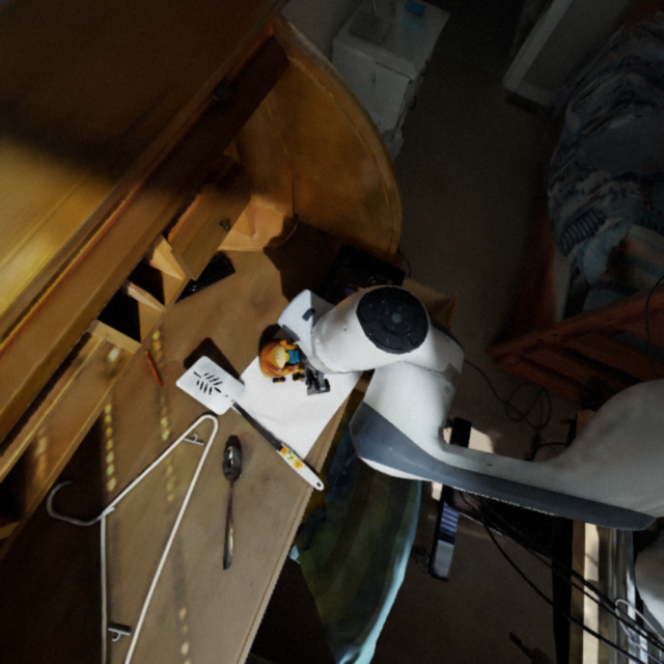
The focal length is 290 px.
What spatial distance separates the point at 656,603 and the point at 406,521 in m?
0.480

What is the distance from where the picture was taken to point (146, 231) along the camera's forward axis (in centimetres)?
32.3

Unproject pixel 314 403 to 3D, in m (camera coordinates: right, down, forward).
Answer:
(-0.038, 0.156, 0.639)

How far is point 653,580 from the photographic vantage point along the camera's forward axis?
0.547 metres

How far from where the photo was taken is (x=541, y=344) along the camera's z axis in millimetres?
1260

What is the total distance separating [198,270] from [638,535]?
101.2cm

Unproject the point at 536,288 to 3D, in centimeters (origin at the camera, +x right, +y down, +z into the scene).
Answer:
(105.6, -22.2, 150.4)

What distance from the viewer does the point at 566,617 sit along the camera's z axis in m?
0.594

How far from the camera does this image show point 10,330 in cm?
25.1

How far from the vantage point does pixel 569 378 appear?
4.886 ft

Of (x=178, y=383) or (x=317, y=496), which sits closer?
(x=178, y=383)

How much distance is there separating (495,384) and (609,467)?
4.699 ft

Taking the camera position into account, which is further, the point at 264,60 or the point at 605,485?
the point at 264,60

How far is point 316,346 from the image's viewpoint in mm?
369

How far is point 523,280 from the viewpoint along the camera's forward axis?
1661 millimetres

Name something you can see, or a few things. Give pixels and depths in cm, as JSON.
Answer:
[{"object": "silver spoon", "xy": [232, 453], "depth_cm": 58.3}, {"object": "white clothes hanger", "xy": [133, 483], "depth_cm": 55.3}, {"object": "spatula", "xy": [204, 363], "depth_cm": 59.5}, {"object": "black tray", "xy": [398, 275], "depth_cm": 72.1}]

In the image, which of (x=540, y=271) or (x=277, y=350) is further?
(x=540, y=271)

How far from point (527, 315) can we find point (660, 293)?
682mm
